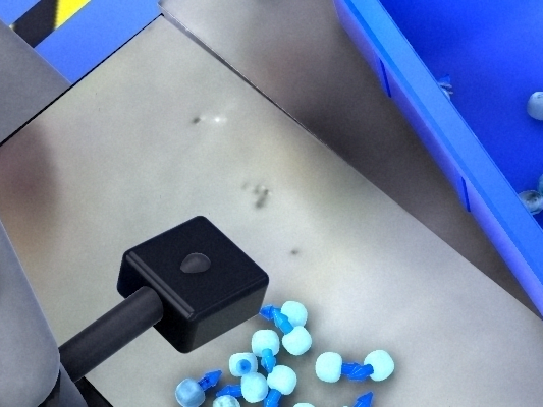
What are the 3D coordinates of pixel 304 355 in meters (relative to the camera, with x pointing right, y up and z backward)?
(0.015, -0.070, -0.739)

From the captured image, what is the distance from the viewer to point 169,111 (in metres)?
0.812

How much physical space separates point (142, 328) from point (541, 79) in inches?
11.19

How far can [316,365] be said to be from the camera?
72.7cm

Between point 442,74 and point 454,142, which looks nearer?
point 454,142

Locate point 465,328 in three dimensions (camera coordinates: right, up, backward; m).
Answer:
(0.088, -0.057, -0.734)

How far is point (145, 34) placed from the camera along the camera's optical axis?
2.744ft

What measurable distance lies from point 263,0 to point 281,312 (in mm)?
183

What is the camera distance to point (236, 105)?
80.8cm

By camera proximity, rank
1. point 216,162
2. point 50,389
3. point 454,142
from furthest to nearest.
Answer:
point 216,162 → point 454,142 → point 50,389

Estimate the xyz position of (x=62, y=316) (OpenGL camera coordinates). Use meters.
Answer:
(-0.099, -0.054, -0.765)

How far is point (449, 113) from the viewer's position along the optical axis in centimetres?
67.4

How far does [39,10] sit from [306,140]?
1.056m

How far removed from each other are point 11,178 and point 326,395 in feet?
0.653

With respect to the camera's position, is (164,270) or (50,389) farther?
(164,270)

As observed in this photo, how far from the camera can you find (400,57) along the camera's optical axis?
691 millimetres

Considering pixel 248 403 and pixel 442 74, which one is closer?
pixel 248 403

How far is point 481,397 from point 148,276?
0.194 metres

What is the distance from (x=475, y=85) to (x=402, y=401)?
16.6 cm

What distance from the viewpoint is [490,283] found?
2.437 feet

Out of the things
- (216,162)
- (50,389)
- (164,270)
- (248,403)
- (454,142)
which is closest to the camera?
(50,389)

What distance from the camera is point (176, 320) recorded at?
1.938 ft

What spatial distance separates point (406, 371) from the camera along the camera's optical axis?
28.66 inches
